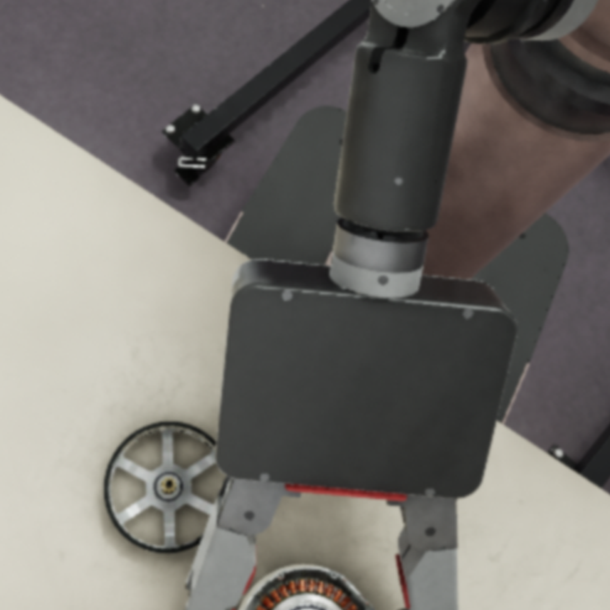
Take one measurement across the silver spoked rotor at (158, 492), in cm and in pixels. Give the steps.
Physical size ≈ 8.4 cm
Edge pixels: (155, 552), (162, 422)
Size in the image = sqrt((162 - 155)^2 + (552 - 422)^2) = 130 px
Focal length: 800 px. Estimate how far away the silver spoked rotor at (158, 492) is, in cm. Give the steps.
Depth = focal length * physical size / size in the image = 800 * 8.4 / 130 = 51.7 cm
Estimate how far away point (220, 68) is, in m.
1.60
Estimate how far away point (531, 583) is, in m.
0.56
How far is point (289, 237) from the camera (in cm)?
122.6
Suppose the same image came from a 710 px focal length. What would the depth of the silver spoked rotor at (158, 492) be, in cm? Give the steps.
Depth = focal length * physical size / size in the image = 710 * 8.4 / 130 = 45.9 cm
